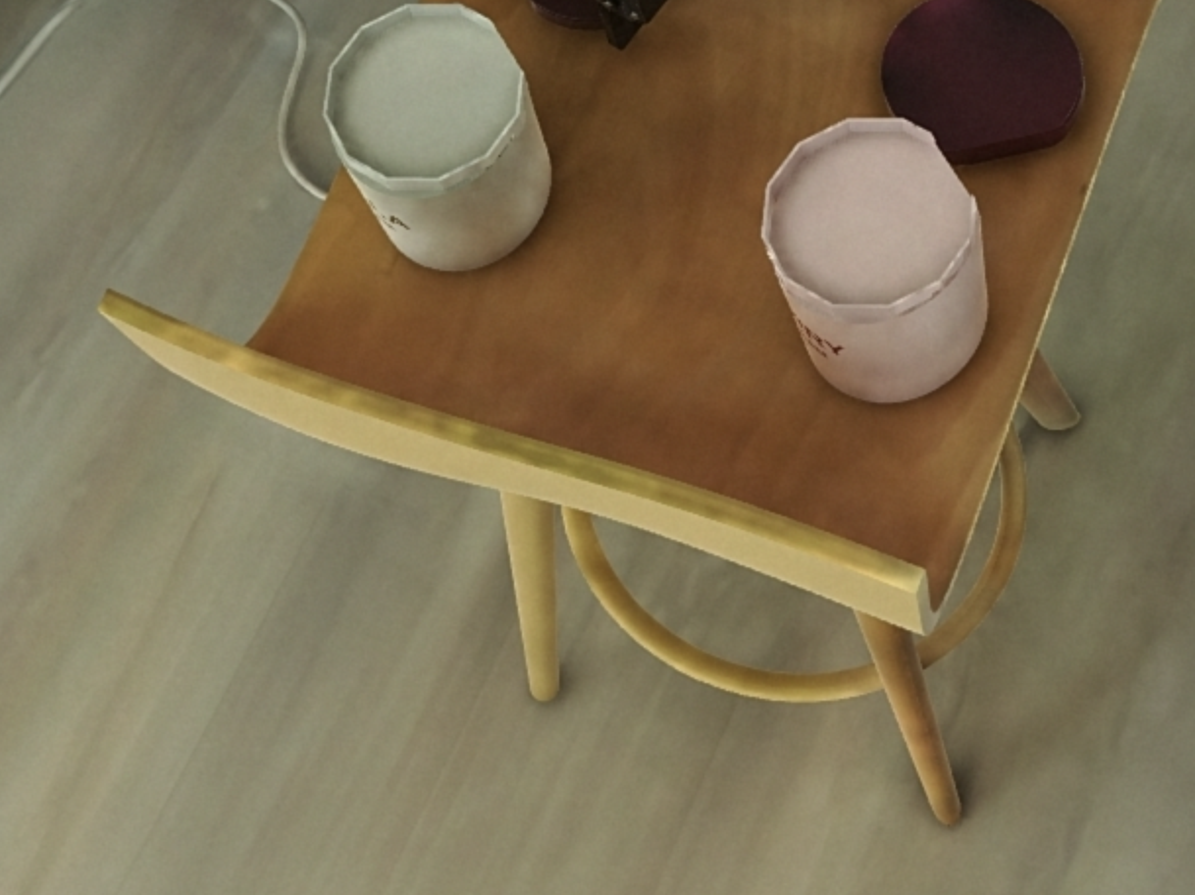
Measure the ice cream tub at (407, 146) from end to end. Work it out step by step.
Real span ≈ 12.0 cm
Opposite edges: (374, 21), (511, 249)
Span in pixels = √((511 - 374)² + (249 - 21)²) = 266 px
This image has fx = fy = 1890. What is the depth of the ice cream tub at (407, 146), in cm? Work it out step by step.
Distance from the camera = focal length × real span / span in pixels = 1890 × 12.0 / 266 = 85.3 cm
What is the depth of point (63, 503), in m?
1.526
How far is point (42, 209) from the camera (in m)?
1.633
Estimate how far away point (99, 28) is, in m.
1.699
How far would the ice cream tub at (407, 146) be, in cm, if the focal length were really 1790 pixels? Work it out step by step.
Distance from the camera = focal length × real span / span in pixels = 1790 × 12.0 / 266 = 80.8 cm
